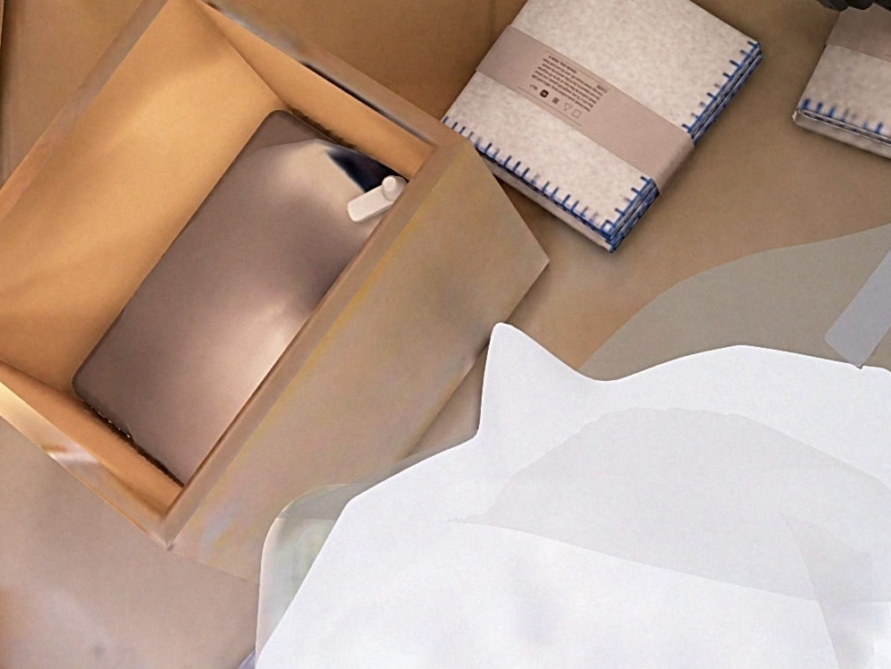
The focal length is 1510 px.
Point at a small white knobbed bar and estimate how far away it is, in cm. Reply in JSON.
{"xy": [365, 206], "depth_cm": 105.5}
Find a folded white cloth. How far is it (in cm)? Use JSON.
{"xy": [609, 54], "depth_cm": 108.1}
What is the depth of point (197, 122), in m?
1.066
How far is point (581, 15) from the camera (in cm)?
109.3
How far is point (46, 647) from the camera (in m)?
1.115
